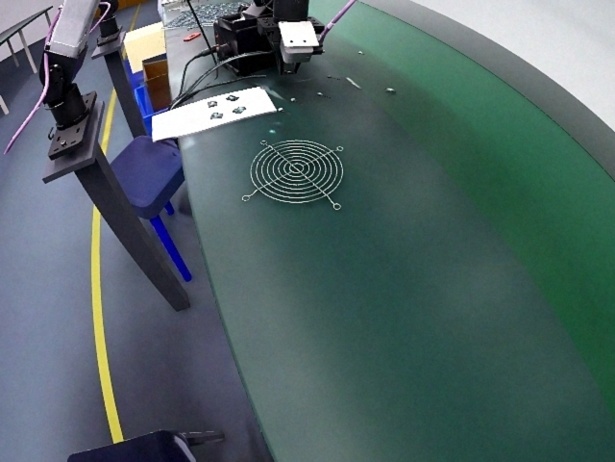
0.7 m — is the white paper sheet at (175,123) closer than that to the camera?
yes

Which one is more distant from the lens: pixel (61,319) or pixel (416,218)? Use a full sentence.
Looking at pixel (61,319) and pixel (416,218), the one further back is pixel (61,319).

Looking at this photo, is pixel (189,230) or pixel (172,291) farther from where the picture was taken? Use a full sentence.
From the camera's viewpoint, the farther of pixel (189,230) and pixel (172,291) is pixel (189,230).

